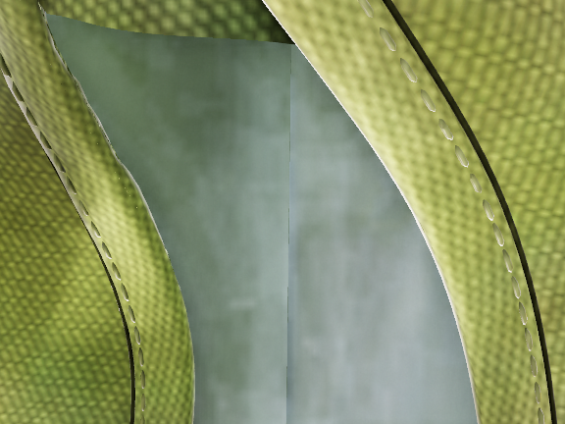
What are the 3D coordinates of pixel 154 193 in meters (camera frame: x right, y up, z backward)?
(-0.017, 0.002, -0.099)

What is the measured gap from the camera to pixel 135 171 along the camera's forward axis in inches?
3.88

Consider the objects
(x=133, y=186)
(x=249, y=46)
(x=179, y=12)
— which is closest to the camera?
(x=179, y=12)

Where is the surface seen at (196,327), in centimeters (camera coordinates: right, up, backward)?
(-1.2, -1.6, -10.1)

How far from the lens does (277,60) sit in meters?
0.095

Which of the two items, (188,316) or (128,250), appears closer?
(128,250)

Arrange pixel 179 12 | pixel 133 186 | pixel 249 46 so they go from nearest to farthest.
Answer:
1. pixel 179 12
2. pixel 133 186
3. pixel 249 46

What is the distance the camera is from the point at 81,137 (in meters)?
0.062

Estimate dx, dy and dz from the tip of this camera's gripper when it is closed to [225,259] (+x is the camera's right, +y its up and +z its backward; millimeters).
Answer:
(-9, 20, -1)

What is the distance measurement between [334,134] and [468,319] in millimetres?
42

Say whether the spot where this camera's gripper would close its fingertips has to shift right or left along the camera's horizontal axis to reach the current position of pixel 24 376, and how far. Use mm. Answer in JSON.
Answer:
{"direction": "left", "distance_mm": 30}

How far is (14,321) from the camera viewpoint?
79mm

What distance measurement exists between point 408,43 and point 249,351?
0.204 feet

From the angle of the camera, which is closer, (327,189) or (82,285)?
(82,285)

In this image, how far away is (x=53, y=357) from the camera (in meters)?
0.080

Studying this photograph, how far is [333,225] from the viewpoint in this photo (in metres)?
0.098

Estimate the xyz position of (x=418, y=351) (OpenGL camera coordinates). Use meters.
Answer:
(0.019, -0.019, -0.100)

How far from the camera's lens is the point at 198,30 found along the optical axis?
48 millimetres

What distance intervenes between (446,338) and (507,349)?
0.038 meters

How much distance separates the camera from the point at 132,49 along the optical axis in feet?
0.318

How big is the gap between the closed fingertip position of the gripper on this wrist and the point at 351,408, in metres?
0.009

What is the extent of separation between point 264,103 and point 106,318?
3.6 cm

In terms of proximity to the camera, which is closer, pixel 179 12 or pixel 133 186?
pixel 179 12

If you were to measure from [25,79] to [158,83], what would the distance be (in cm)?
3.9

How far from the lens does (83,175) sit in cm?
6.7

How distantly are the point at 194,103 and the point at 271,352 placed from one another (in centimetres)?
3.5
